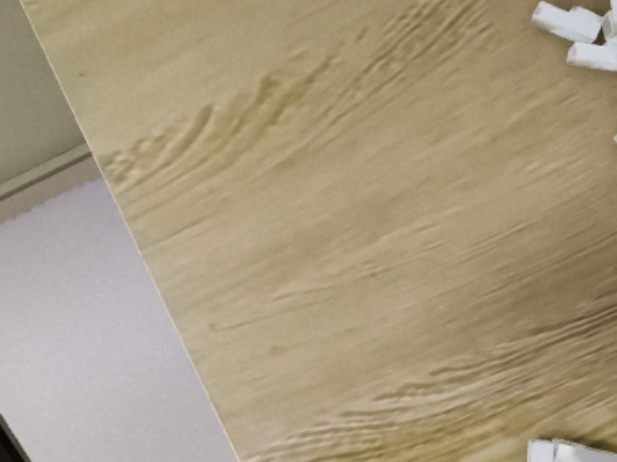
- Give me the fingertip distance to the connector seen at (580, 451).
- 18.0 cm
